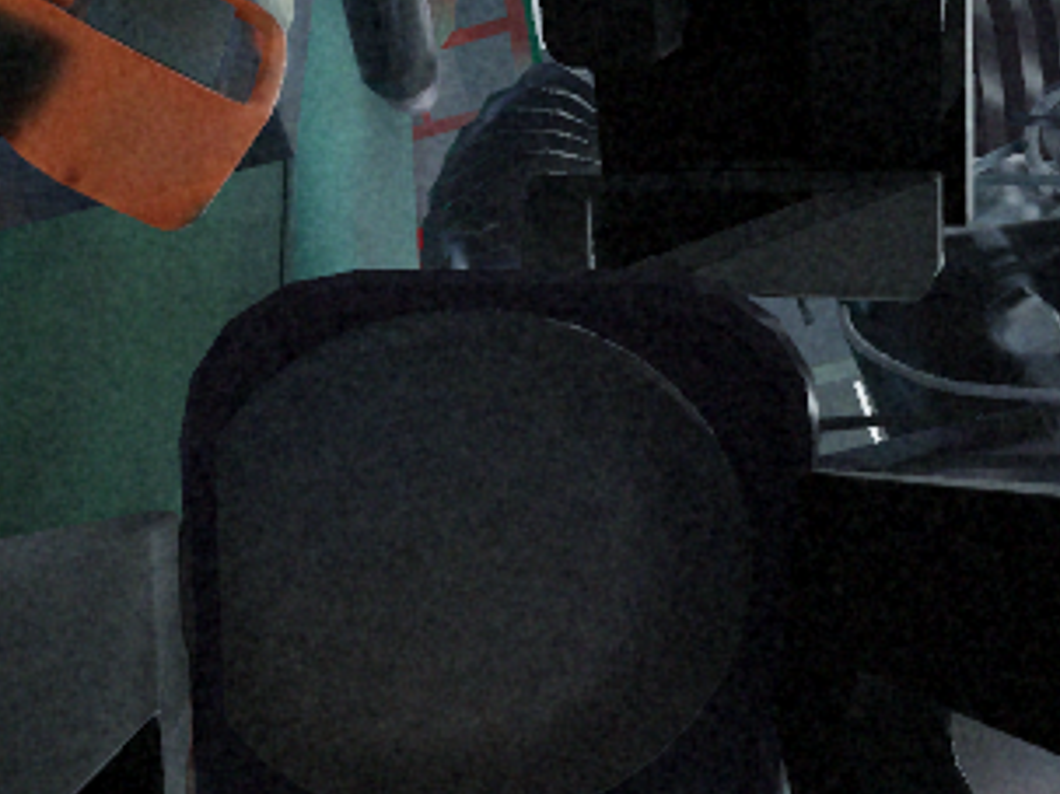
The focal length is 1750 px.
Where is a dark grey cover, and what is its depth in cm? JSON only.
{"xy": [543, 571], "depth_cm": 10.1}
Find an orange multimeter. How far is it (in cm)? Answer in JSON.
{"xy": [148, 117], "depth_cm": 49.7}
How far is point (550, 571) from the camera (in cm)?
10.1
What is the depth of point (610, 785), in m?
0.106
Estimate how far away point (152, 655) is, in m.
0.087
